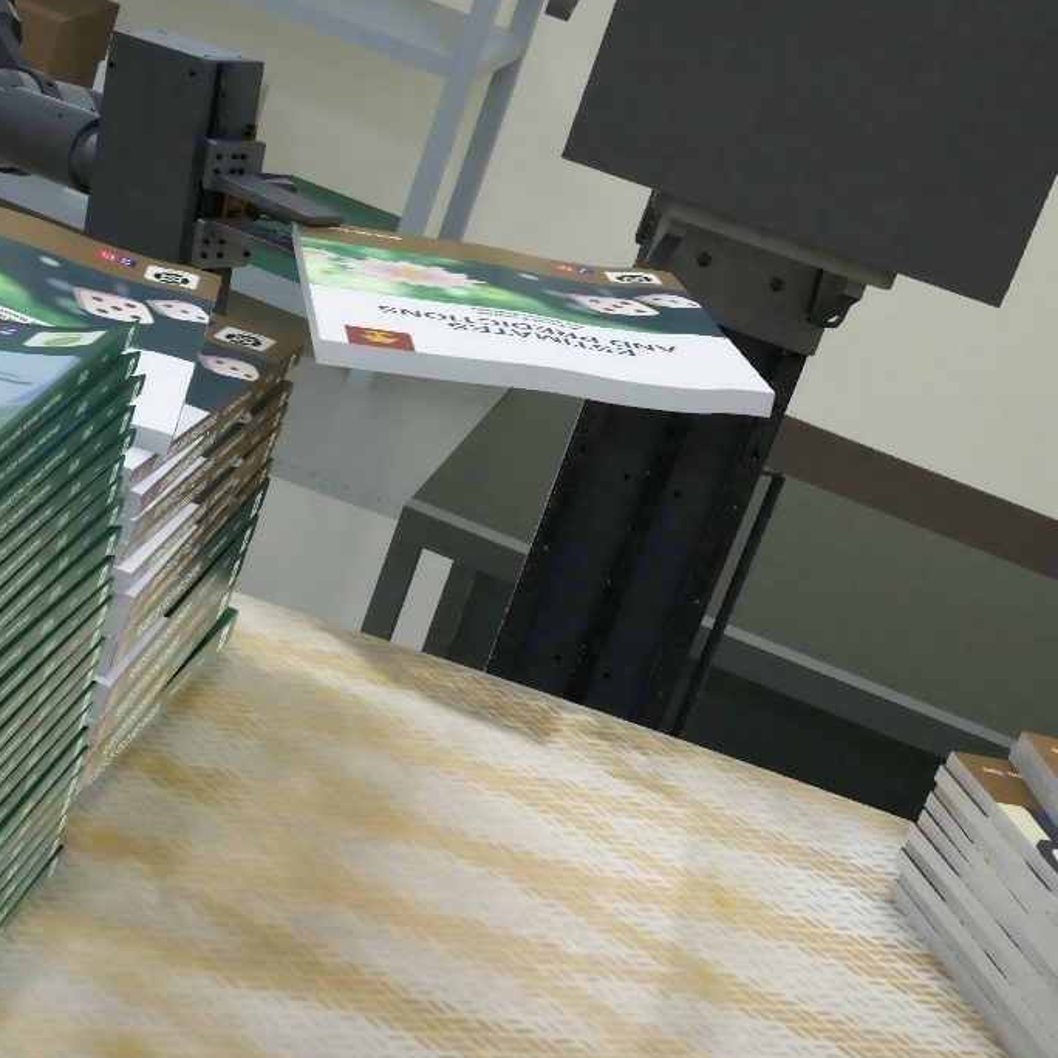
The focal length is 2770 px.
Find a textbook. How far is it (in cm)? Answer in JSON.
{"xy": [658, 324], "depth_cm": 138.6}
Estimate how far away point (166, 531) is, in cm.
129.7
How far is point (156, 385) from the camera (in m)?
1.30
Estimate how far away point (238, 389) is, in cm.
137.0
